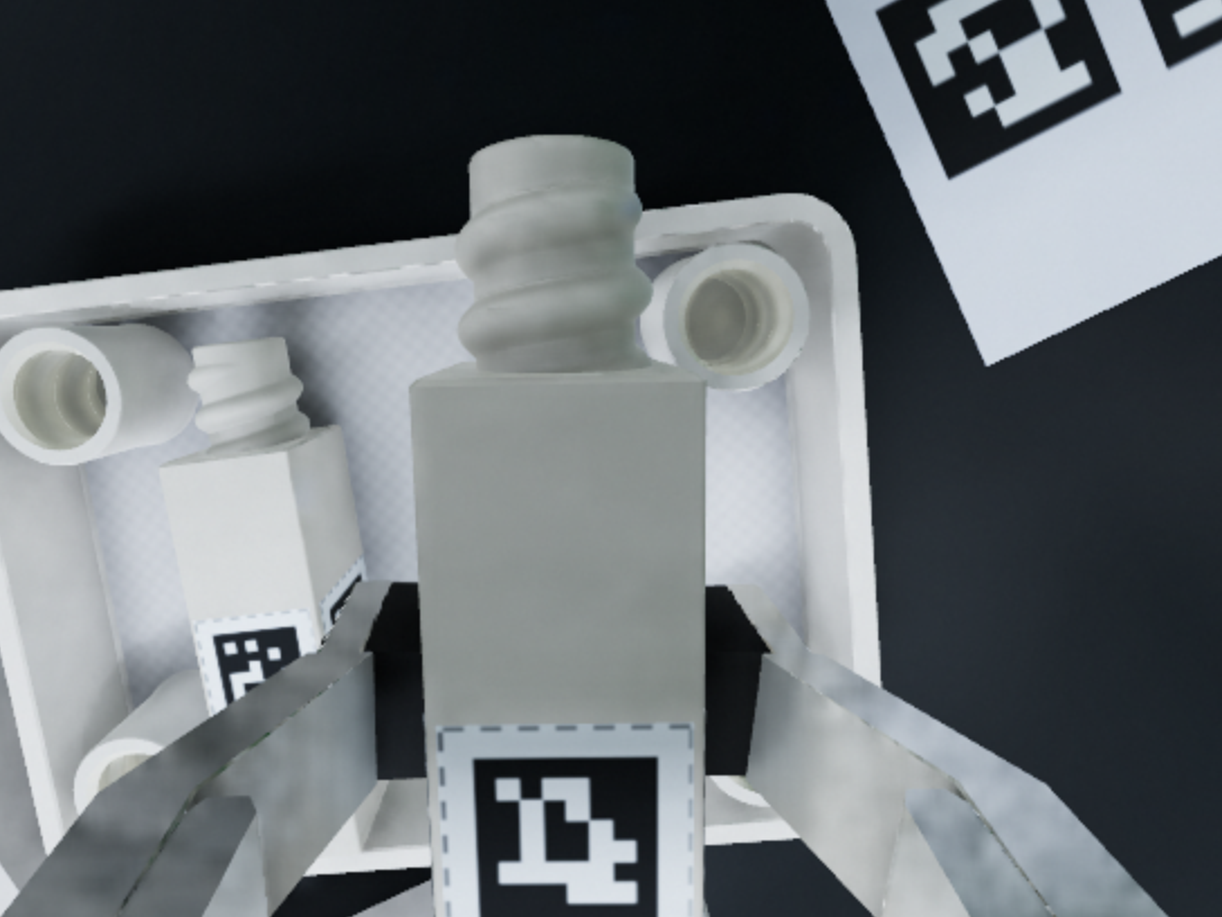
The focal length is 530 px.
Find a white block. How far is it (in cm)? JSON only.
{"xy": [587, 432], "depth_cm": 5.3}
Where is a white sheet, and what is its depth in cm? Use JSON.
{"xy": [1131, 19], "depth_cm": 13.7}
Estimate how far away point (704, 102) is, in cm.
14.2
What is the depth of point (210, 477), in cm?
11.8
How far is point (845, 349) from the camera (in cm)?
11.6
